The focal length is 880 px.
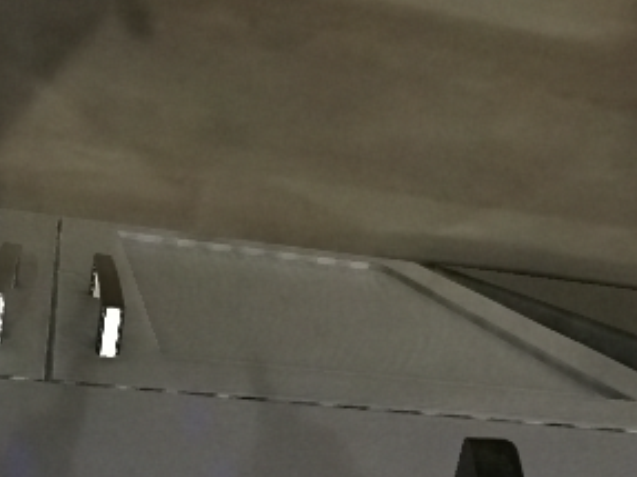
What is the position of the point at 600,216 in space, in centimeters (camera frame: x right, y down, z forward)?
(39.0, -2.9, 126.1)

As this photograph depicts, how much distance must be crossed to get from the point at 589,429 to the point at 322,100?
71.6 centimetres

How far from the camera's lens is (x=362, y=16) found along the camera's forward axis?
1.125 m

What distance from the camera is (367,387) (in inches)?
19.20

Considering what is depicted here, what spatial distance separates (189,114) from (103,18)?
0.149 metres

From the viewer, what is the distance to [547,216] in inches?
48.77

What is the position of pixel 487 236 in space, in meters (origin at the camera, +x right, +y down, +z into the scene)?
(0.227, -0.002, 1.219)

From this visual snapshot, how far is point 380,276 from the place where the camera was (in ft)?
3.186

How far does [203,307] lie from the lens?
0.658m

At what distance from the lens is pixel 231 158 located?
3.633 ft

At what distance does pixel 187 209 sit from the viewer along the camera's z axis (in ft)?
3.616

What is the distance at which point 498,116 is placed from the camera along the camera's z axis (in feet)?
3.922

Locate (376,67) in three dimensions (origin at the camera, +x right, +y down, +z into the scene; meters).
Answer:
(0.071, -0.215, 1.140)

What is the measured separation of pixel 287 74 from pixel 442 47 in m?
0.207

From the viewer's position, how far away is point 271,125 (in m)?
1.115
